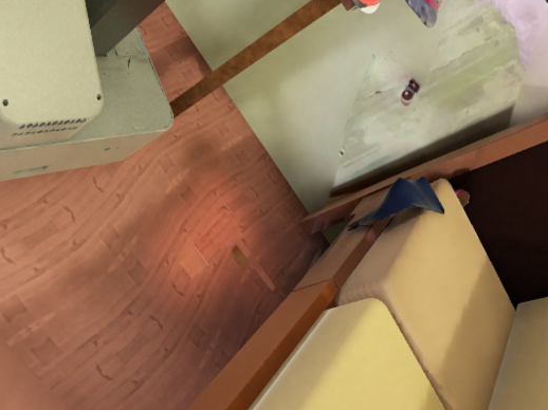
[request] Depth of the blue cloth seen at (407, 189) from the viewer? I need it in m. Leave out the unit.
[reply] 1.39
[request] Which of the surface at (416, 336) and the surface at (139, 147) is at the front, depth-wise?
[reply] surface at (416, 336)
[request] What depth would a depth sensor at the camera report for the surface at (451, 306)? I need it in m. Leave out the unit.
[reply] 1.32
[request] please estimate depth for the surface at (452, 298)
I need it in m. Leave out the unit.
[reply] 1.34
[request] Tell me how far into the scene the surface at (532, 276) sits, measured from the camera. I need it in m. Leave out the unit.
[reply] 1.64
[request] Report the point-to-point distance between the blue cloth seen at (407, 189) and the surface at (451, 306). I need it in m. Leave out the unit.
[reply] 0.29
